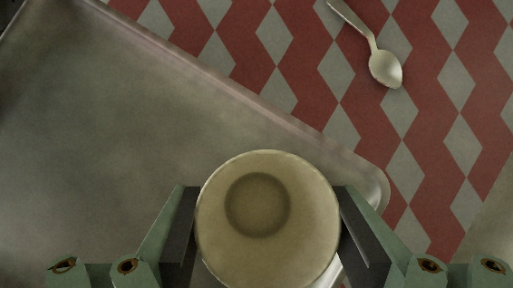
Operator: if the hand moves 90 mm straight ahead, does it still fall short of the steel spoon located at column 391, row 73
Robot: Yes
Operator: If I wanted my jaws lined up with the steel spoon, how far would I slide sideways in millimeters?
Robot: 168 mm right
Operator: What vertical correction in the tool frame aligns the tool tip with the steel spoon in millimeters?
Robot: 30 mm up
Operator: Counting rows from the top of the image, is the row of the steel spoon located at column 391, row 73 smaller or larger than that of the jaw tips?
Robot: Smaller
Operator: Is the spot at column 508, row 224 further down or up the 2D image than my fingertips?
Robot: Down
